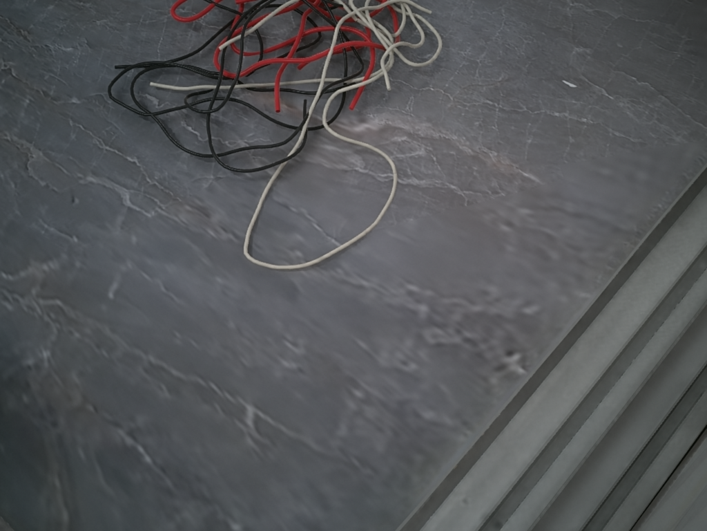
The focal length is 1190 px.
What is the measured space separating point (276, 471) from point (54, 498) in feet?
0.344

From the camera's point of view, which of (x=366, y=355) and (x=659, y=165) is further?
(x=659, y=165)

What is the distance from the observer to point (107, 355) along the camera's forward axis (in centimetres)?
59.7

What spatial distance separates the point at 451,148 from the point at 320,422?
185mm

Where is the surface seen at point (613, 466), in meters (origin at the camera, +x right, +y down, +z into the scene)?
(0.139, 0.107, 0.634)

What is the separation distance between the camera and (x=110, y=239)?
2.071 ft

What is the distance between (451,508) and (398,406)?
0.185 ft

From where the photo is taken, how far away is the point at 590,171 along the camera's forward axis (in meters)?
0.675

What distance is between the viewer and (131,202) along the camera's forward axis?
0.644 meters

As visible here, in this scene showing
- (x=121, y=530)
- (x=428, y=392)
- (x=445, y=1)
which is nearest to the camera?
(x=121, y=530)

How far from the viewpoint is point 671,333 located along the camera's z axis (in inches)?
25.40

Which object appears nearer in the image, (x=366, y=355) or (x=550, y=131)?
(x=366, y=355)

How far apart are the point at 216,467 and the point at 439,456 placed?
0.108 meters

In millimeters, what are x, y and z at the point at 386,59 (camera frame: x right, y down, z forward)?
(20, -122, 707)

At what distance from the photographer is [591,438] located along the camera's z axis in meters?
0.611

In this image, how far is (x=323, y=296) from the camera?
62.2 cm

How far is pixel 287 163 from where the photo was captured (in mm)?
664
